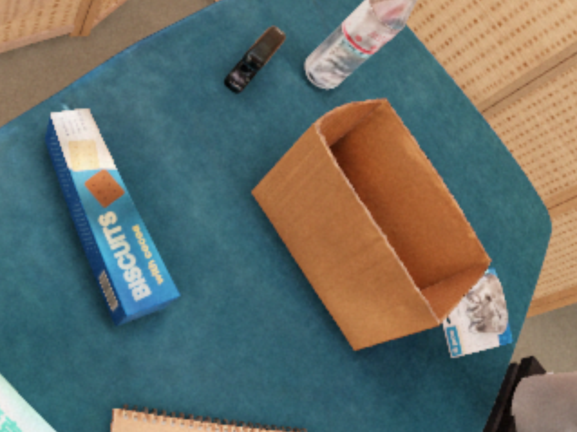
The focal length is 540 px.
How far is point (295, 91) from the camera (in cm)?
74.2
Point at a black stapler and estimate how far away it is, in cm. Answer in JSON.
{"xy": [254, 56], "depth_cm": 63.3}
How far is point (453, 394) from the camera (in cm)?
72.5
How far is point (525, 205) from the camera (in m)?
1.003
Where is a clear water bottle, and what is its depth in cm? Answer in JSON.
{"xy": [333, 67], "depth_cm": 72.0}
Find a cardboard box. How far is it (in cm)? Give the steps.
Location: (368, 237)
Endpoints: (308, 128), (437, 325)
Apparent size = sqrt((437 - 308)^2 + (325 - 128)^2) = 235 px
Real size: about 24.1 cm
Distance = focal length * real size / apparent size = 540 * 24.1 / 235 = 55.4 cm
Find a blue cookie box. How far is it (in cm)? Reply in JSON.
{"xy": [141, 270], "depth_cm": 47.9}
